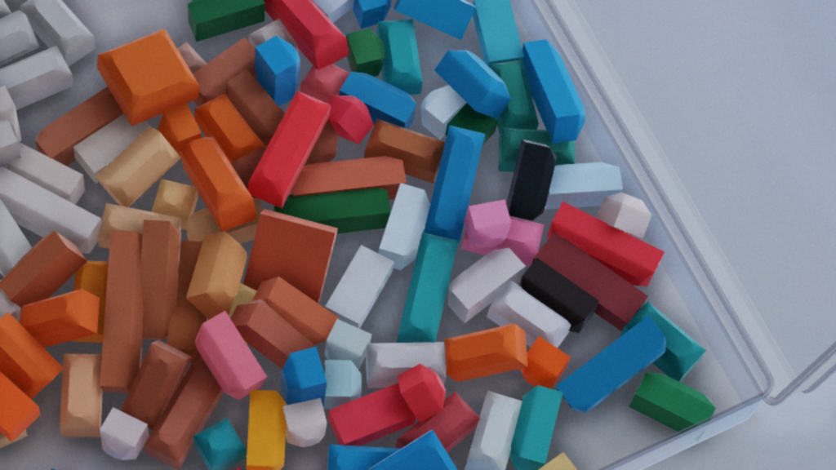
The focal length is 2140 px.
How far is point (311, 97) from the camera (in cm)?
39.9
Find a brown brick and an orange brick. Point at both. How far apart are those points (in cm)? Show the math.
Brown brick: at (46, 262), depth ≈ 38.3 cm
Orange brick: at (140, 85), depth ≈ 39.6 cm
Gap across the image ≈ 3.6 cm
Depth gap = 39.6 - 38.3 = 1.3 cm
Straight-line distance = √(gap across the image² + depth gap²) = √(3.6² + 1.3²) = 3.8 cm
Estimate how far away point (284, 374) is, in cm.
37.7
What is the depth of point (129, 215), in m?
0.393
